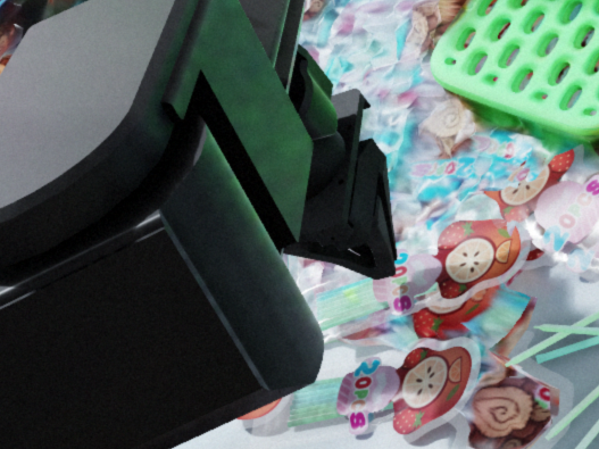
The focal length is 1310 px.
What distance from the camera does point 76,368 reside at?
1.248 feet

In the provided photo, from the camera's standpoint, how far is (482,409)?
2.431 ft

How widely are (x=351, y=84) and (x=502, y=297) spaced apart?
210 mm

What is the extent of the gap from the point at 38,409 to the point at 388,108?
0.534 meters

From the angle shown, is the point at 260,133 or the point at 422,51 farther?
the point at 422,51

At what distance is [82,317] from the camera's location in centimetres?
37.3

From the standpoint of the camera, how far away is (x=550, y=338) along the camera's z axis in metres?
0.749

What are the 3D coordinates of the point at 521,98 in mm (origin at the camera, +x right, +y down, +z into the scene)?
(136, -78, 814)

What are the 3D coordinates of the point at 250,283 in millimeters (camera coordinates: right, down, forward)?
(-15, 18, 396)

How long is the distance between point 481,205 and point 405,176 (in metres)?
0.062

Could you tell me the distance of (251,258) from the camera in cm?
39.9

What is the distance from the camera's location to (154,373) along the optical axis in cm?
38.4

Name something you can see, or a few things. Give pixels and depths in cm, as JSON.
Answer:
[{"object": "green plastic container", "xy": [525, 101], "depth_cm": 81.1}]

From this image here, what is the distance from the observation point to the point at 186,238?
1.234 feet

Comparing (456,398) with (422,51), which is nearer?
(456,398)

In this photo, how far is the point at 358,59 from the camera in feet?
3.016

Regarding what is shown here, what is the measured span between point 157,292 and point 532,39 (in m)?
0.516

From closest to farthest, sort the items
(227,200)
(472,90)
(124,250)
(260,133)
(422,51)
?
1. (124,250)
2. (227,200)
3. (260,133)
4. (472,90)
5. (422,51)
